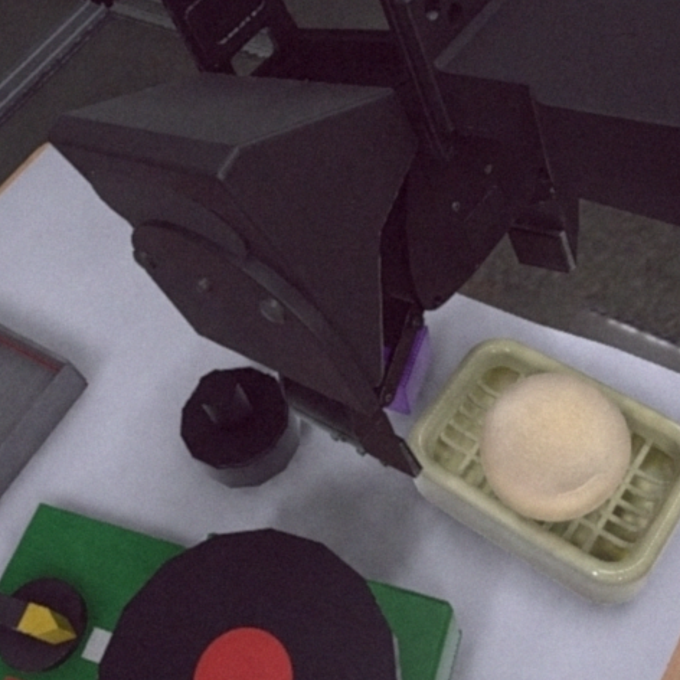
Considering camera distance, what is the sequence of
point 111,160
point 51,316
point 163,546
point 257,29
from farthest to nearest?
point 51,316 > point 163,546 > point 257,29 > point 111,160

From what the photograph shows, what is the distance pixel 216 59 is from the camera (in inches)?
10.58

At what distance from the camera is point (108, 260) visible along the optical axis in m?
0.54

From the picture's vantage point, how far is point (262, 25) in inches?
11.01

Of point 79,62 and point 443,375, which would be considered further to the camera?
point 79,62

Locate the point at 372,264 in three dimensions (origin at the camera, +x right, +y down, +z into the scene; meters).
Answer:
(0.009, -0.020, 0.219)

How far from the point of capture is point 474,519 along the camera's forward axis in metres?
0.39

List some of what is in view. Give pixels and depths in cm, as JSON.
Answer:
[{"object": "round cream soap", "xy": [562, 440], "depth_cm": 36.1}, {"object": "weight", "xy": [229, 425], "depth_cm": 41.6}]

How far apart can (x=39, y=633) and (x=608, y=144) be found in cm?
33.0

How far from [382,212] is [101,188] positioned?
0.276 ft

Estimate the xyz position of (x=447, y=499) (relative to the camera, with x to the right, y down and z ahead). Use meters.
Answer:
(0.051, 0.076, 0.396)

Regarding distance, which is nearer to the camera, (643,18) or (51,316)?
(643,18)

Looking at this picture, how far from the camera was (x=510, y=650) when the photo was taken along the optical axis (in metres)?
0.38

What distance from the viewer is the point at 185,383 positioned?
0.48 meters

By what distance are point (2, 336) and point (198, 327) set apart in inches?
10.75

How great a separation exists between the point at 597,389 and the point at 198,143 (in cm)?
24.7

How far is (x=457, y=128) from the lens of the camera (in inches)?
8.38

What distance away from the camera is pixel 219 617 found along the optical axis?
293 mm
